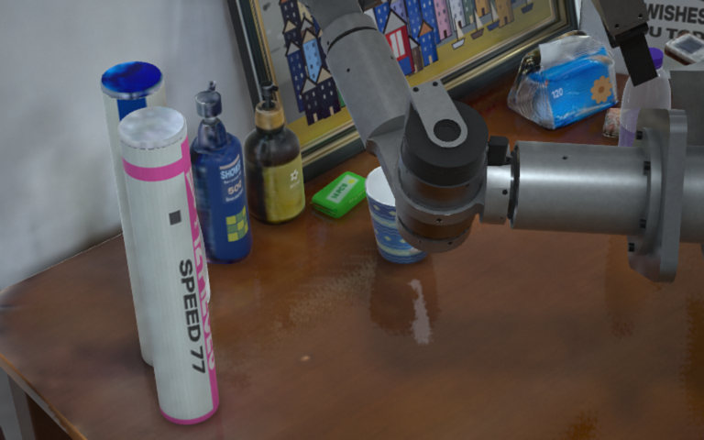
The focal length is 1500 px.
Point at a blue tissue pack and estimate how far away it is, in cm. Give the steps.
Position in the image: (567, 82)
Edges: (508, 107), (614, 56)
Apparent span = √((614 − 508)² + (107 − 56)²) = 118 px
Actual span ≈ 16.7 cm
Depth = focal length × actual span ÷ apparent span = 1500 × 16.7 ÷ 118 = 212.3 cm
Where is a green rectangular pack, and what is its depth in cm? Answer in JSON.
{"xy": [342, 191], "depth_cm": 201.2}
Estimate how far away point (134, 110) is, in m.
1.550
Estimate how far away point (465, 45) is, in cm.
221.0
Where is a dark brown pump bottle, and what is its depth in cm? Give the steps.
Position in the image: (272, 198)
Edges: (243, 155), (300, 150)
Apparent span = √((300 − 243)² + (155 − 150)²) = 57 px
Actual span ≈ 7.4 cm
Depth = focal length × actual span ÷ apparent span = 1500 × 7.4 ÷ 57 = 194.7 cm
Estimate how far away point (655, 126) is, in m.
1.360
